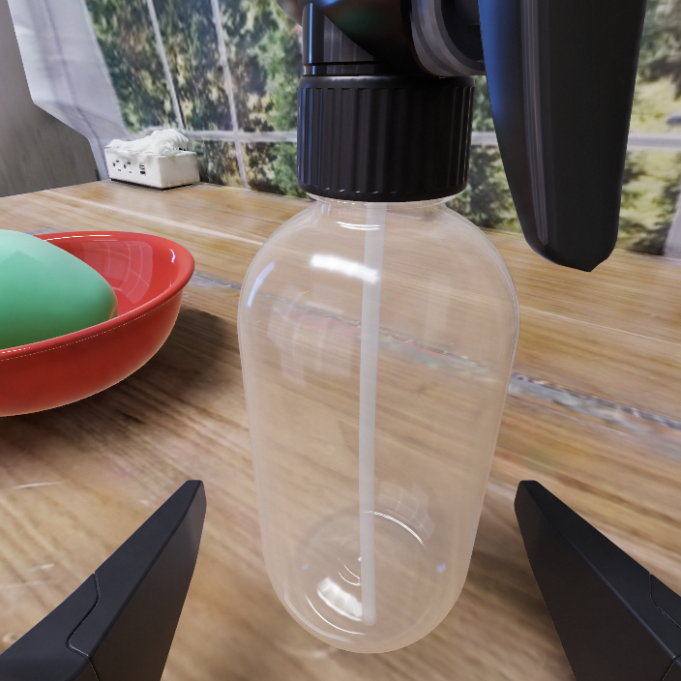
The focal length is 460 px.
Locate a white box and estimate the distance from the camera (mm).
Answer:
[174,167], 662 mm

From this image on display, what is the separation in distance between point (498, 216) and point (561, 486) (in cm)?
36.3

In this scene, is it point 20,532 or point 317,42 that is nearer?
point 317,42

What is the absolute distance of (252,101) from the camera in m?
0.58

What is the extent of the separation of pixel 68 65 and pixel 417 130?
2.718 feet

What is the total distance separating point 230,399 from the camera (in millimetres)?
230

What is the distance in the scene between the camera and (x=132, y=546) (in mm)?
97

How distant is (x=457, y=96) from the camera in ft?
0.24

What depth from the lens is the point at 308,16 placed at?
72 millimetres

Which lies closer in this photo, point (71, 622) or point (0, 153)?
point (71, 622)

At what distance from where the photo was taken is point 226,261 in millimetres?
405

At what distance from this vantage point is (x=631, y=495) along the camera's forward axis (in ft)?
0.59

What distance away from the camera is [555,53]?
0.04m

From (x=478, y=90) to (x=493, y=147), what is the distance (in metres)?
0.06

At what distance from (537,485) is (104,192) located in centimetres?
71.2

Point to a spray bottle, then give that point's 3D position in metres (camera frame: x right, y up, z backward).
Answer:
(354, 295), at (0.002, 0.007, -0.075)

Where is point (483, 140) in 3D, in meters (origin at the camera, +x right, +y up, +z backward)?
(0.142, 0.199, -0.459)

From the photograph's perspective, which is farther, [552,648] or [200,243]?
[200,243]

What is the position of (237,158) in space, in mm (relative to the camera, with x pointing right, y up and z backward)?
(-147, 259, -647)

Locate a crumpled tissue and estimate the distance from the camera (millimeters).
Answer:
(150,143), 661 millimeters
